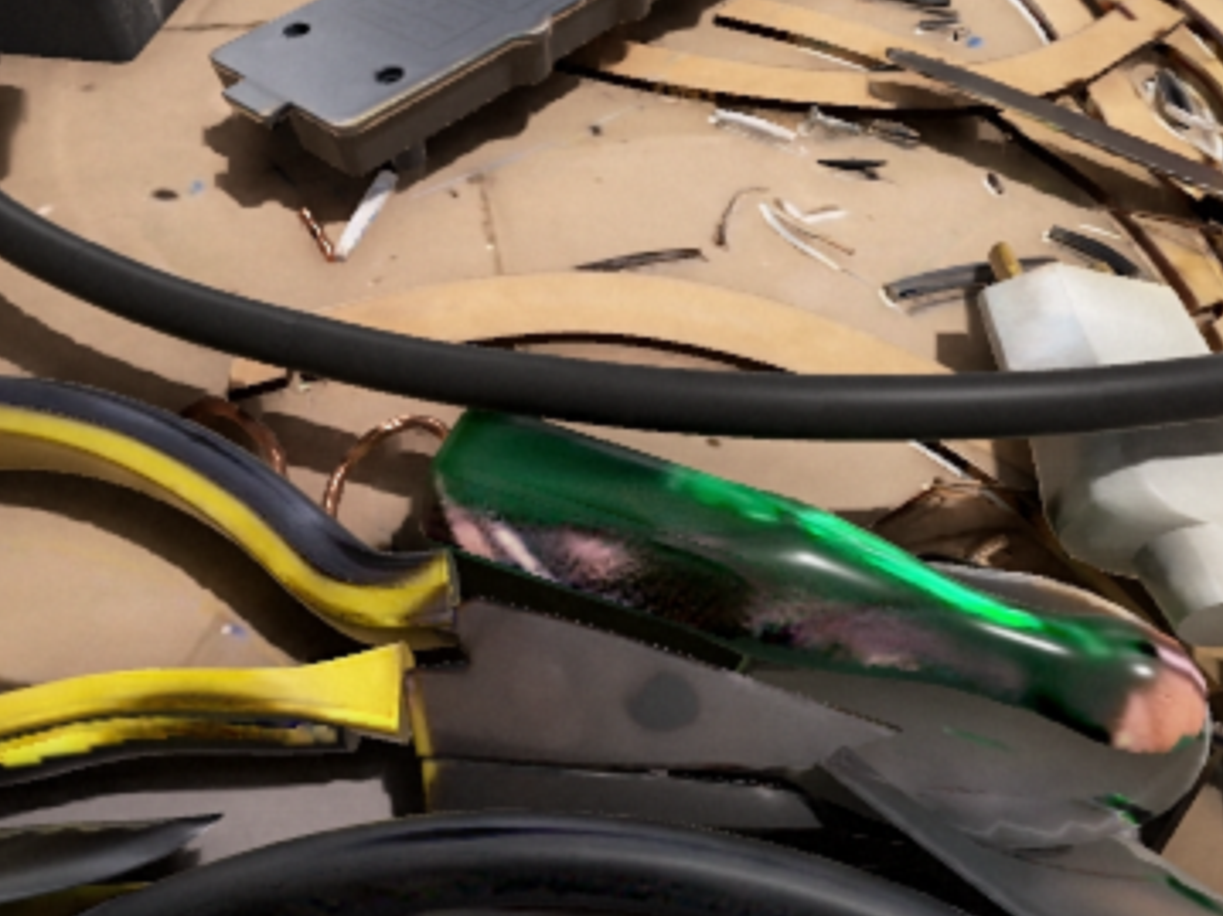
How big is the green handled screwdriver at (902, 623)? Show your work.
True size ≈ 9.5 cm
Edges: (433, 458), (1198, 728)
Size in pixels = √((1198 − 433)² + (728 − 458)²) = 811 px
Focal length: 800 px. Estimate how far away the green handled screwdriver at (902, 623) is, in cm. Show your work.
Depth = focal length × true size ÷ size in pixels = 800 × 9.5 ÷ 811 = 9.4 cm
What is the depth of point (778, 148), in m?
0.181
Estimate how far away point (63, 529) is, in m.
0.116
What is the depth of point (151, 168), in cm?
16.5
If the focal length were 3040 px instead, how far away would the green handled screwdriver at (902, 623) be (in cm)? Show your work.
Depth = focal length × true size ÷ size in pixels = 3040 × 9.5 ÷ 811 = 35.6 cm
